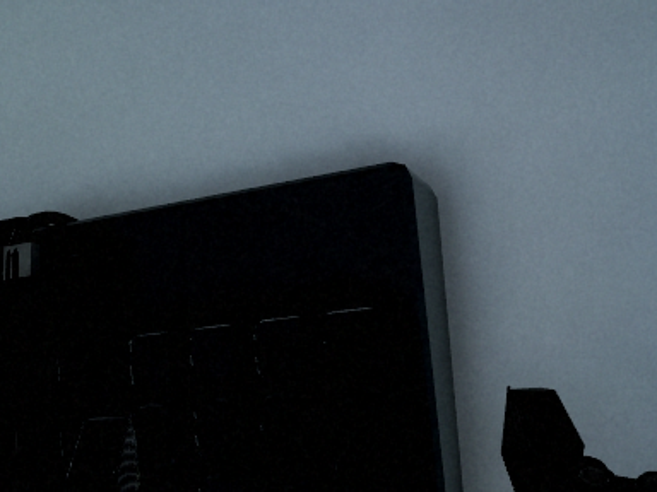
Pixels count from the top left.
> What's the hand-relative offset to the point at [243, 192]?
Left by 0.015 meters, up by 0.013 meters, forward by 0.083 meters
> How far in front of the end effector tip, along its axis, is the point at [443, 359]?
0.047 meters
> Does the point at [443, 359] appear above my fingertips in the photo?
Yes
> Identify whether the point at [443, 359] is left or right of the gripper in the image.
Right
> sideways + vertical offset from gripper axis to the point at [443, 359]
Right by 0.035 meters, down by 0.018 meters
